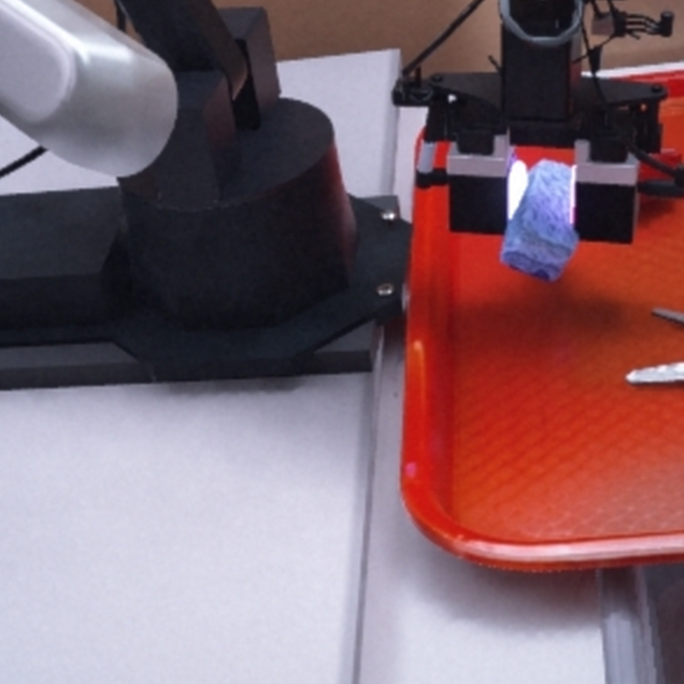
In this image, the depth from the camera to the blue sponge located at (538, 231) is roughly 83.3 cm.
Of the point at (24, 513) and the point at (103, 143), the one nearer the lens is the point at (103, 143).
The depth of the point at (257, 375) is 85.6 cm.
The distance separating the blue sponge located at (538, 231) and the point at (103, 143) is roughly 49.6 cm.
